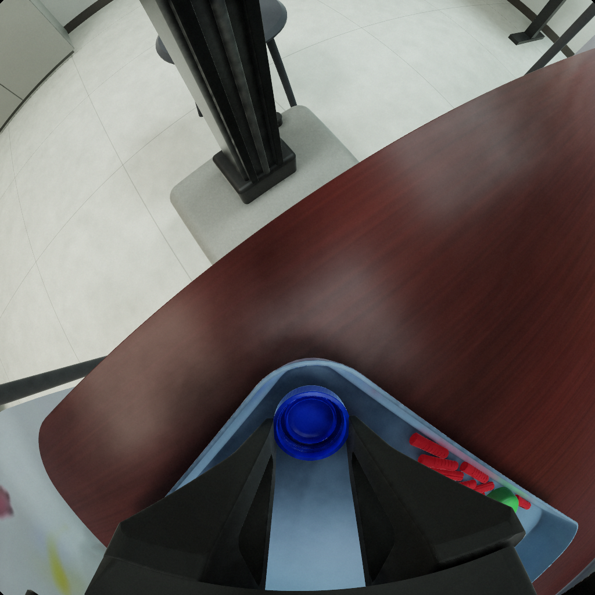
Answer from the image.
From the camera's point of view, which is nearer: pixel column 356, row 516 or the red wall anchor at column 416, row 438?
Pixel column 356, row 516.
From the camera's point of view, which is nearer: the blue bottle cap at column 301, row 432 or pixel column 222, row 423?
The blue bottle cap at column 301, row 432.
From the camera's point of view, which is nearer: pixel column 368, row 0 or pixel column 312, row 582?
Pixel column 312, row 582.
Please determine how far apart the blue bottle cap at column 301, row 432 and the red wall anchor at column 416, row 438 are. Use cm.
5.9 centimetres.
What's the depth of pixel column 572, row 390 in this frame? Use cm.
12.7 centimetres.
What's the distance from my viewpoint to pixel column 448, row 418? Use cm.
12.9 centimetres.
distance camera pixel column 502, row 404
Use cm.
12.8 centimetres.
